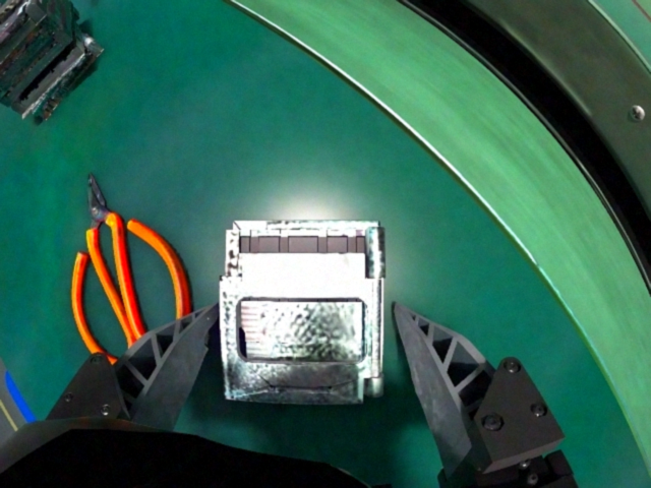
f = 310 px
Tell me the distance from the viewpoint to the spot at (2, 131). I need it in centimetres. Answer: 16.2cm.
Tell me the distance from the viewpoint to the orange handled scissors located at (97, 204). I need it in centimetres. Answer: 14.8cm.
Tell me the distance from the viewpoint to the spot at (492, 8). I need it in centimetres. Answer: 13.1cm.
Tell me the distance from the viewpoint to the spot at (35, 162). I need it in centimetres. Answer: 15.8cm.
Tell me the distance from the viewpoint to the spot at (187, 178). I need it in centimetres. Answer: 15.5cm.
